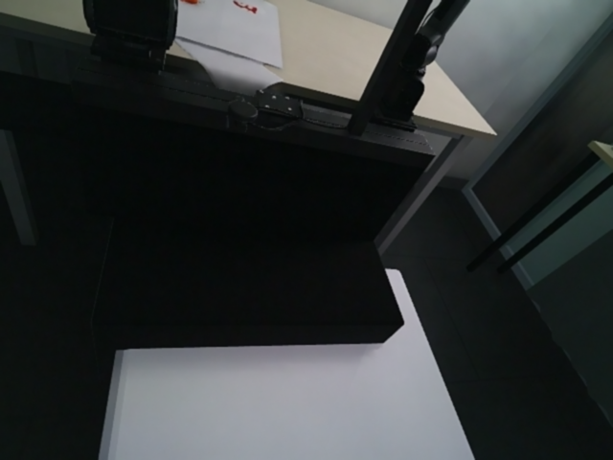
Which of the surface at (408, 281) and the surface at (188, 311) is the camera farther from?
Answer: The surface at (408, 281)
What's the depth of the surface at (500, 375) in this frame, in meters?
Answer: 1.49 meters
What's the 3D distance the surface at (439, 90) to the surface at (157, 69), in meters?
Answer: 0.91 meters
